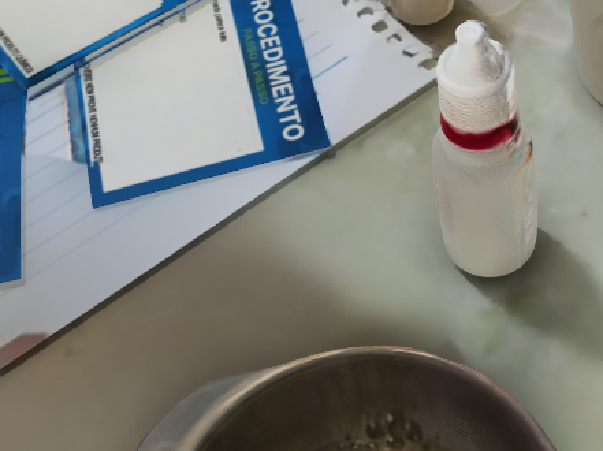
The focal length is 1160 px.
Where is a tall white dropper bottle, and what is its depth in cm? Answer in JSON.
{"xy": [469, 201], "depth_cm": 28.9}
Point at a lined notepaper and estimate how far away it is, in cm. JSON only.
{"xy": [59, 243], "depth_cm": 33.5}
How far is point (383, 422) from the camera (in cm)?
28.5
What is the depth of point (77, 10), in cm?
38.6
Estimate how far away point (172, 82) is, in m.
0.37
